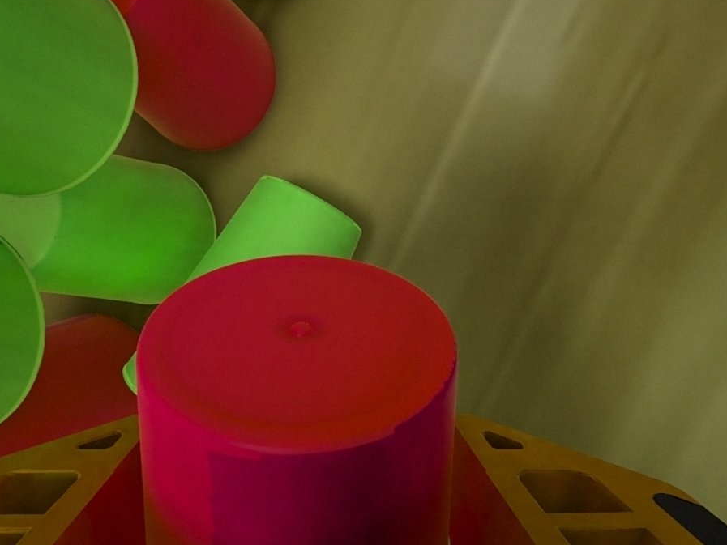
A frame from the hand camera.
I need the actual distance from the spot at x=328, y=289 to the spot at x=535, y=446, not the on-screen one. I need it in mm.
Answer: 41 mm
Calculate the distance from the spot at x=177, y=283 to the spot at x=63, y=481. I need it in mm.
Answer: 137 mm
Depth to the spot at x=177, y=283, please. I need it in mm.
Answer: 201 mm
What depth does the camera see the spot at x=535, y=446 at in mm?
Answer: 81 mm
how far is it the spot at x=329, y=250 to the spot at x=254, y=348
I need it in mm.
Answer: 109 mm
